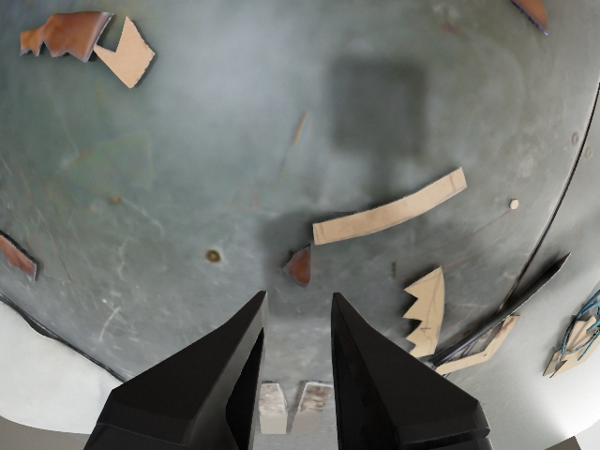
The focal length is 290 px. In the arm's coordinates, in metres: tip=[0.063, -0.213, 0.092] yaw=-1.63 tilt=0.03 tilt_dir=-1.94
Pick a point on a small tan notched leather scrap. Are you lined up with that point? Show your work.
Small tan notched leather scrap: pixel (131, 43)
Where the gripper would land: (299, 245)
Gap right in the image ≈ -0.080 m
Gap up in the image ≈ 0.108 m
Image right, in the arm's axes = (cos(yaw), sin(yaw)) = (cos(-1.63), sin(-1.63)) = (-0.059, -0.998)
Image up, in the arm's axes = (-sin(yaw), cos(yaw)) = (0.998, -0.059)
Move = gap right × image right + gap up × image up = -0.080 × (-0.059, -0.998) + 0.108 × (0.998, -0.059) = (0.113, 0.073) m
Target = tip + move = (0.063, -0.213) + (0.113, 0.073) = (0.176, -0.140) m
Length of the move = √(0.113² + 0.073²) = 0.135 m
Lined up (within 0.02 m)? 0.135 ≥ 0.02, so no
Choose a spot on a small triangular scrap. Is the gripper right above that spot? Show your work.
Small triangular scrap: pixel (295, 265)
Where the gripper would land: (299, 245)
Gap right in the image ≈ -0.002 m
Gap up in the image ≈ -0.012 m
Image right, in the arm's axes = (cos(yaw), sin(yaw)) = (cos(-1.63), sin(-1.63)) = (-0.059, -0.998)
Image up, in the arm's axes = (-sin(yaw), cos(yaw)) = (0.998, -0.059)
Move = gap right × image right + gap up × image up = -0.002 × (-0.059, -0.998) + (-0.012) × (0.998, -0.059) = (-0.012, 0.003) m
Target = tip + move = (0.063, -0.213) + (-0.012, 0.003) = (0.051, -0.210) m
Length of the move = √((-0.012)² + 0.003²) = 0.012 m
Lined up (within 0.02 m)? 0.012 < 0.02, so yes
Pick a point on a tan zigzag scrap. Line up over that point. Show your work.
Tan zigzag scrap: pixel (434, 309)
Where the gripper would land: (299, 245)
Gap right in the image ≈ 0.090 m
Gap up in the image ≈ -0.048 m
Image right, in the arm's axes = (cos(yaw), sin(yaw)) = (cos(-1.63), sin(-1.63)) = (-0.059, -0.998)
Image up, in the arm's axes = (-sin(yaw), cos(yaw)) = (0.998, -0.059)
Move = gap right × image right + gap up × image up = 0.090 × (-0.059, -0.998) + (-0.048) × (0.998, -0.059) = (-0.053, -0.087) m
Target = tip + move = (0.063, -0.213) + (-0.053, -0.087) = (0.010, -0.300) m
Length of the move = √((-0.053)² + (-0.087)²) = 0.102 m
Lined up before moving (within 0.02 m)? 0.102 ≥ 0.02, so no
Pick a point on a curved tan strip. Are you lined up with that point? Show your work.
Curved tan strip: pixel (357, 227)
Where the gripper would land: (299, 245)
Gap right in the image ≈ 0.029 m
Gap up in the image ≈ 0.013 m
Image right, in the arm's axes = (cos(yaw), sin(yaw)) = (cos(-1.63), sin(-1.63)) = (-0.059, -0.998)
Image up, in the arm's axes = (-sin(yaw), cos(yaw)) = (0.998, -0.059)
Move = gap right × image right + gap up × image up = 0.029 × (-0.059, -0.998) + 0.013 × (0.998, -0.059) = (0.011, -0.030) m
Target = tip + move = (0.063, -0.213) + (0.011, -0.030) = (0.074, -0.243) m
Length of the move = √(0.011² + (-0.030)²) = 0.032 m
Lined up (within 0.02 m)? 0.032 ≥ 0.02, so no
